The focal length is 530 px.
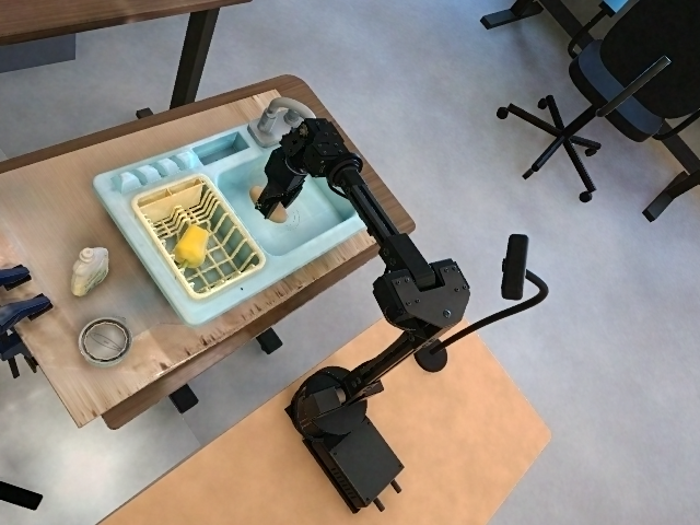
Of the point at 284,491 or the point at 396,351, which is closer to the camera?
the point at 396,351

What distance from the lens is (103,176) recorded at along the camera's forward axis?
75.4 cm

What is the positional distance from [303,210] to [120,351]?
39.3 centimetres

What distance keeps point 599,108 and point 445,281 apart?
6.660 ft

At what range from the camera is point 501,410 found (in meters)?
0.997

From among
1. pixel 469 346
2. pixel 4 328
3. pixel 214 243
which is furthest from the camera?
pixel 469 346

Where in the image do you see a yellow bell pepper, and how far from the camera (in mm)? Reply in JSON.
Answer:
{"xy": [194, 255], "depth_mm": 770}

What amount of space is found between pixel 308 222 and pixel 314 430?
1.181 ft

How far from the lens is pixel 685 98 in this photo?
2.012 meters

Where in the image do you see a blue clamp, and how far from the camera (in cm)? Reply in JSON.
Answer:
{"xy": [18, 275], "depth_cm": 70.2}

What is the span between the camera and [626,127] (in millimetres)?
2213

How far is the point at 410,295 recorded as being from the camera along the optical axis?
21.01 inches

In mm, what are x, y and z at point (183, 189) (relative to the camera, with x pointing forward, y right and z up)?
(821, -260, 114)

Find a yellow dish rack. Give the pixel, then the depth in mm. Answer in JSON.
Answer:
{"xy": [144, 206], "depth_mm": 756}

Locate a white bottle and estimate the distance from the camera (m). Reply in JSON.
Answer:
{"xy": [85, 272], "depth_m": 0.697}

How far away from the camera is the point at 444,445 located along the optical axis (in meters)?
0.912

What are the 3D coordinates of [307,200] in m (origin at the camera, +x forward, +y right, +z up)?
(0.965, -0.077, 0.113)

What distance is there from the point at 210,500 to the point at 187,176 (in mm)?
468

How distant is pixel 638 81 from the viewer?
2.031 m

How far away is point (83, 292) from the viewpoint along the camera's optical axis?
2.420ft

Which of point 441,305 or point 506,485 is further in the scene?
point 506,485
